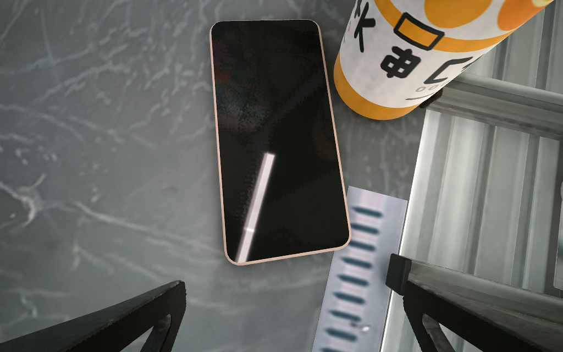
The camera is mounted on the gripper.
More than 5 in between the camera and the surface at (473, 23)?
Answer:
Nope.
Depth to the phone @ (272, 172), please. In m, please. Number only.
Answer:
0.158
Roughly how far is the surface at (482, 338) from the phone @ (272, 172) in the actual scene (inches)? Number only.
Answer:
4.6
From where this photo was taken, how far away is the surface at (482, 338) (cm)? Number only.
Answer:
6.6
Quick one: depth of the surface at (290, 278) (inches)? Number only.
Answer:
6.2
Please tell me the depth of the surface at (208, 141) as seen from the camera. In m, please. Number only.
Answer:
0.170
